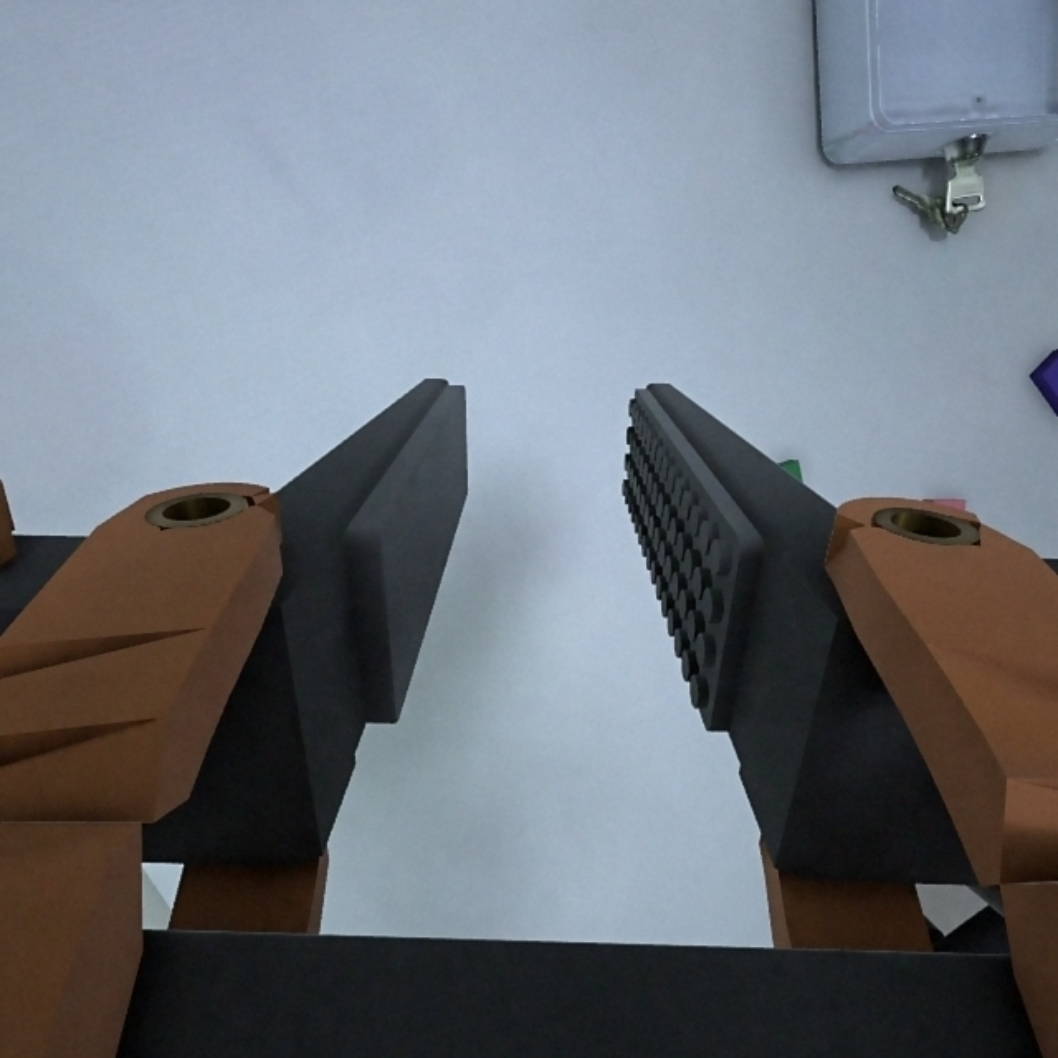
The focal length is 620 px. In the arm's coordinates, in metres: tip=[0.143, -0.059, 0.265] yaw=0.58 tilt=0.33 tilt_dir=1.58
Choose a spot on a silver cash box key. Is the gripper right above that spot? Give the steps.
Silver cash box key: at (971, 187)
Where the gripper would land: (471, 440)
Offset right in the image ≈ 0.222 m
Offset up in the image ≈ 0.118 m
Image right, in the arm's axes = (cos(yaw), sin(yaw)) = (cos(0.58), sin(0.58)) = (0.836, 0.548)
Image up, in the arm's axes = (-sin(yaw), cos(yaw)) = (-0.548, 0.836)
Move = offset right · image right + offset up · image up = 0.222 · (0.836, 0.548) + 0.118 · (-0.548, 0.836) = (0.121, 0.220) m
Target = tip + move = (0.143, -0.059) + (0.121, 0.220) = (0.264, 0.161) m
Distance to move = √(0.121² + 0.220²) = 0.251 m
Lined up (within 0.02 m)? 0.251 ≥ 0.02, so no
